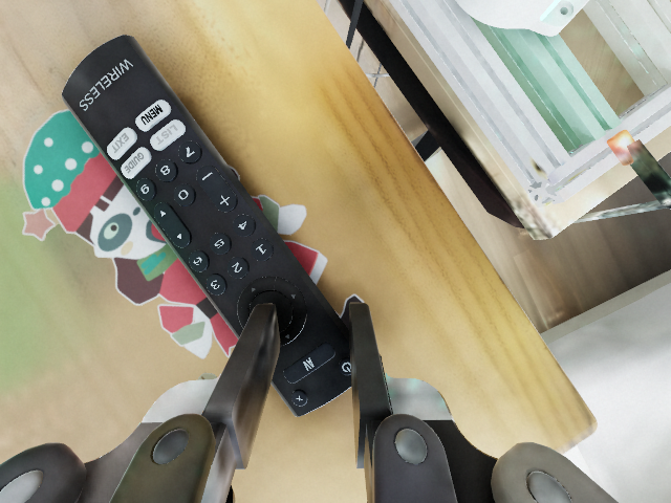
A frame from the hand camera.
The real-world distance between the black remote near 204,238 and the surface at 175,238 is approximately 1.1 cm.
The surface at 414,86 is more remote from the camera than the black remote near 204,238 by 27.9 cm.
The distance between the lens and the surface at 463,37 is 29.1 cm.
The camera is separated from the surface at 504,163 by 32.0 cm.
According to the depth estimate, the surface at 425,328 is 10.7 cm from the camera.
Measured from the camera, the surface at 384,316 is 10.7 cm away.
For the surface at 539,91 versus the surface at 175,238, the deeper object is the surface at 539,91.
